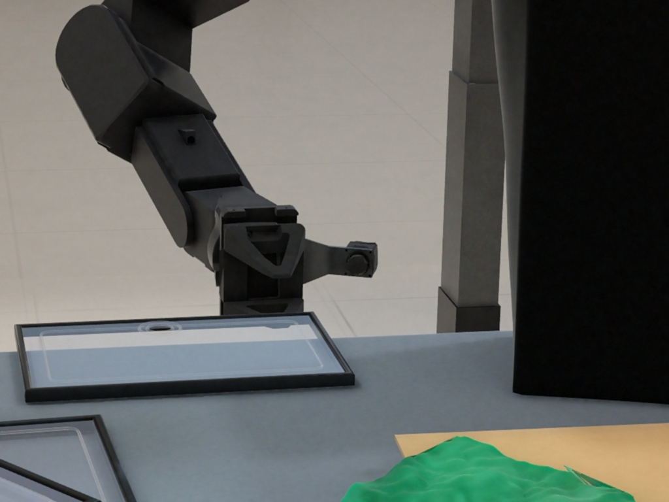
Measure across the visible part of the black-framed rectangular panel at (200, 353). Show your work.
Physical size ≈ 23.7 cm
Endpoints: (18, 363), (337, 347)
Size in pixels = √((337 - 18)² + (363 - 347)²) = 319 px
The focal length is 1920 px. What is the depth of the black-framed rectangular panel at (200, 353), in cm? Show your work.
Depth = focal length × physical size / size in pixels = 1920 × 23.7 / 319 = 142.6 cm
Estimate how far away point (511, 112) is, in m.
1.374
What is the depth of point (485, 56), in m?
2.013
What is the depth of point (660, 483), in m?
1.173
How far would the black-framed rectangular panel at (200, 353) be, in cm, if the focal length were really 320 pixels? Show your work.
Depth = focal length × physical size / size in pixels = 320 × 23.7 / 319 = 23.8 cm
